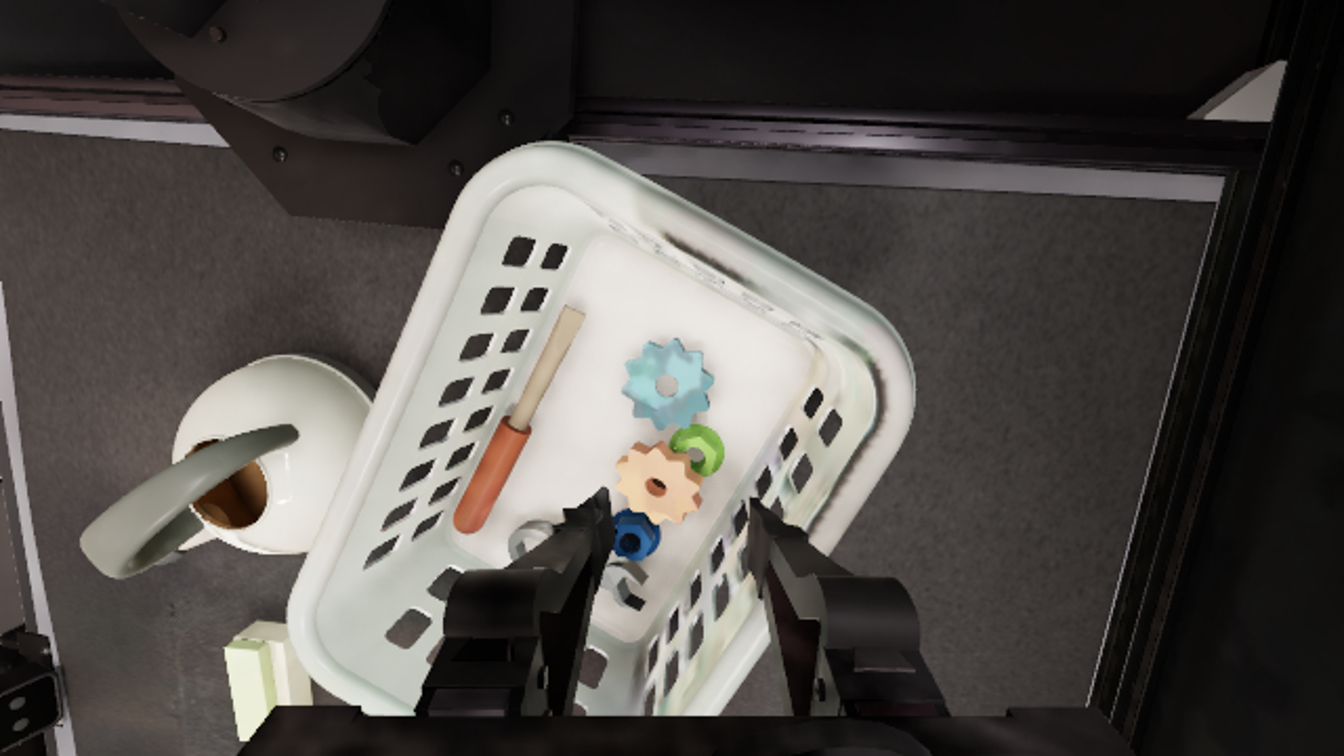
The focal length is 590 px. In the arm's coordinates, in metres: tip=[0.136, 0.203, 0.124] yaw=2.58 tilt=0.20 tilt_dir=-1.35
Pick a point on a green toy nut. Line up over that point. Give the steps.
Green toy nut: at (681, 442)
Where the gripper would land: (712, 406)
Offset right in the picture ~ -0.016 m
Offset up in the picture ~ -0.017 m
Picture right, in the arm's axes = (cos(yaw), sin(yaw)) = (cos(2.58), sin(2.58)) = (-0.846, 0.533)
Picture up, in the arm's axes = (-sin(yaw), cos(yaw)) = (-0.533, -0.846)
Move = offset right * picture right + offset up * picture up = -0.016 * (-0.846, 0.533) + (-0.017) * (-0.533, -0.846) = (0.023, 0.006) m
Target = tip + move = (0.136, 0.203) + (0.023, 0.006) = (0.159, 0.209) m
Distance to move = sqrt(0.023**2 + 0.006**2) = 0.024 m
Lined up before the move (within 0.02 m)? 0.024 >= 0.02, so no
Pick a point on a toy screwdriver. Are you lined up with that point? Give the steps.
Toy screwdriver: at (467, 521)
Where the gripper would land: (712, 406)
Offset right in the picture ~ -0.145 m
Offset up in the picture ~ -0.071 m
Picture right, in the arm's axes = (cos(yaw), sin(yaw)) = (cos(2.58), sin(2.58)) = (-0.846, 0.533)
Picture up, in the arm's axes = (-sin(yaw), cos(yaw)) = (-0.533, -0.846)
Move = offset right * picture right + offset up * picture up = -0.145 * (-0.846, 0.533) + (-0.071) * (-0.533, -0.846) = (0.161, -0.017) m
Target = tip + move = (0.136, 0.203) + (0.161, -0.017) = (0.297, 0.186) m
Distance to move = sqrt(0.161**2 + (-0.017)**2) = 0.162 m
Lined up (within 0.02 m)? 0.162 >= 0.02, so no
